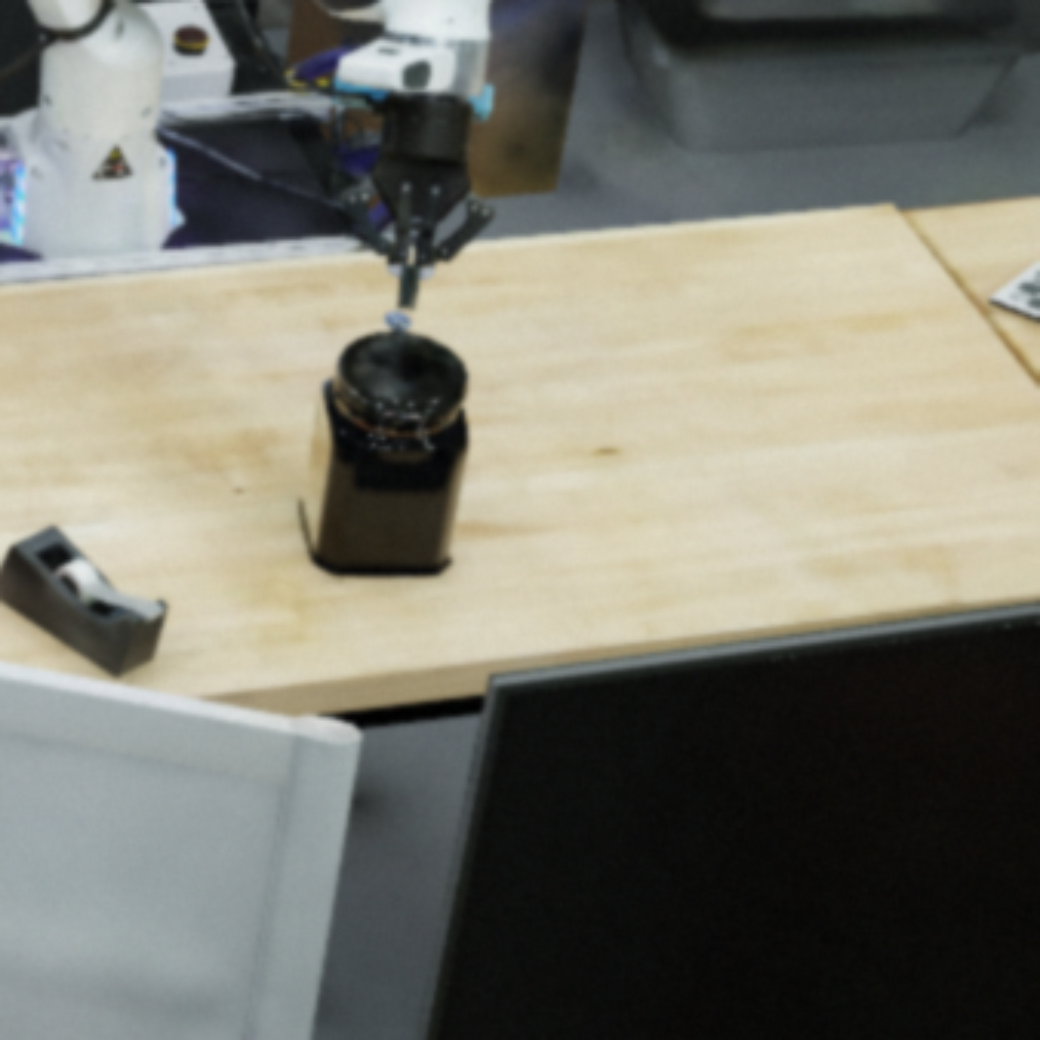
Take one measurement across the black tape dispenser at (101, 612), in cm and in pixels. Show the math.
True size: about 14.6 cm
Endpoints: (8, 550), (156, 649)
Apparent size = sqrt((156 - 8)^2 + (649 - 550)^2) = 178 px
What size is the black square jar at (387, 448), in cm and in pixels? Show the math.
True size: about 21.9 cm
Endpoints: (368, 577), (408, 317)
Apparent size = sqrt((408 - 368)^2 + (577 - 317)^2) = 263 px
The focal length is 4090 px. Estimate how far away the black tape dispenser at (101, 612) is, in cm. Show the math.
Depth = focal length * true size / apparent size = 4090 * 14.6 / 178 = 335.5 cm
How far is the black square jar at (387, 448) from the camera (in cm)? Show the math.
Depth = focal length * true size / apparent size = 4090 * 21.9 / 263 = 340.6 cm
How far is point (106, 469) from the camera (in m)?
3.489
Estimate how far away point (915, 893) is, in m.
2.339
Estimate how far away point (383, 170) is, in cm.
339.6
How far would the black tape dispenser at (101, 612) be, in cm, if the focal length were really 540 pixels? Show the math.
Depth = focal length * true size / apparent size = 540 * 14.6 / 178 = 44.3 cm
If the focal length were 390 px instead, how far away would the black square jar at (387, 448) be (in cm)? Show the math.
Depth = focal length * true size / apparent size = 390 * 21.9 / 263 = 32.5 cm
